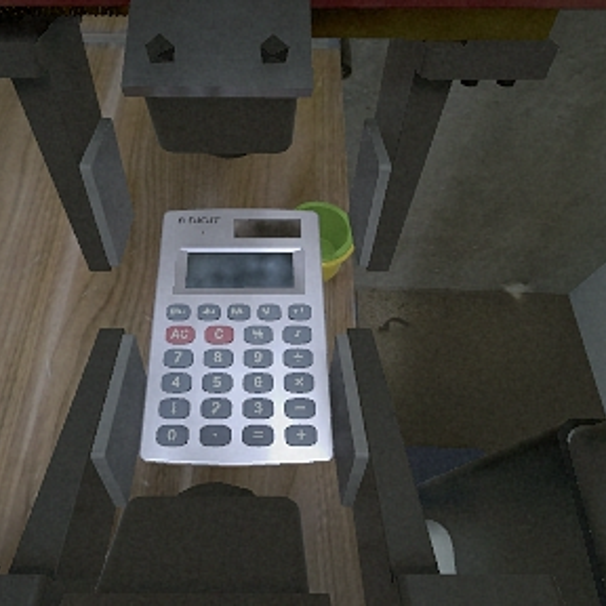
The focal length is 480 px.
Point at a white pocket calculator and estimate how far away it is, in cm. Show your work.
Location: (266, 291)
Endpoints: (152, 337), (325, 337)
Span in pixels = 325 - 152 = 173 px
Real span ~ 5.4 cm
Distance = focal length * real span / span in pixels = 480 * 5.4 / 173 = 15.0 cm
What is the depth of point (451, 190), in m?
1.00
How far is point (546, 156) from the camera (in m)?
0.91
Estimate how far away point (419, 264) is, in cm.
124.7
